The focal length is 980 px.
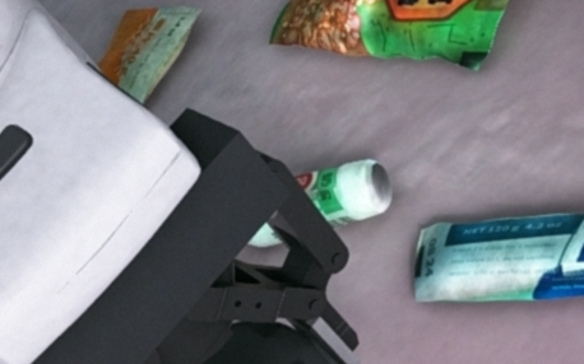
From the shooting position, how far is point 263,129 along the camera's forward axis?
0.723 meters

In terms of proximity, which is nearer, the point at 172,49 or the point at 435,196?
the point at 435,196

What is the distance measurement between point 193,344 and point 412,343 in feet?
0.720

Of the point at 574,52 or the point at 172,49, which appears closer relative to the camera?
the point at 574,52

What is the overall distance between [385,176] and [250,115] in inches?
6.77

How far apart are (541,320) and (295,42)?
33.8 centimetres

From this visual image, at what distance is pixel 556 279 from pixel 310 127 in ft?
0.841

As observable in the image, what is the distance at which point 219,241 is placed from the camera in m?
0.244

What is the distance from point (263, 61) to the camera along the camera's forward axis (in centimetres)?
78.0

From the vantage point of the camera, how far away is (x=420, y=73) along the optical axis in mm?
672

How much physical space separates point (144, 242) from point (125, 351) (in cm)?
3.3

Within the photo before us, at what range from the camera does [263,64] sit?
0.778 metres

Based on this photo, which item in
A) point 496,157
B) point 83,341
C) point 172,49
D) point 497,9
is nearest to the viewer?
point 83,341

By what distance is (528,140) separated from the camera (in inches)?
22.82

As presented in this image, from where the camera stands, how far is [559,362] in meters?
0.474

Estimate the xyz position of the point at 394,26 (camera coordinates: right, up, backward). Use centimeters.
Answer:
(7.1, 10.8, -67.9)

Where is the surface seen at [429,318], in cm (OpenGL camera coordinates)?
(7.5, -7.5, -53.3)

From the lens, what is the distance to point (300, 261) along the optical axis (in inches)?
14.45

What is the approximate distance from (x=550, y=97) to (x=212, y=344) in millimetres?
332

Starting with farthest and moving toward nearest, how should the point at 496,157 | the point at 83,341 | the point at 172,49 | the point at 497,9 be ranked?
the point at 172,49, the point at 497,9, the point at 496,157, the point at 83,341

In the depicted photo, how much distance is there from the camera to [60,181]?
8.47 inches

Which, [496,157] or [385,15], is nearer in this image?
[496,157]

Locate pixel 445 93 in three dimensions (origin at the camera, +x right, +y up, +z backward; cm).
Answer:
(10.1, 5.8, -64.5)
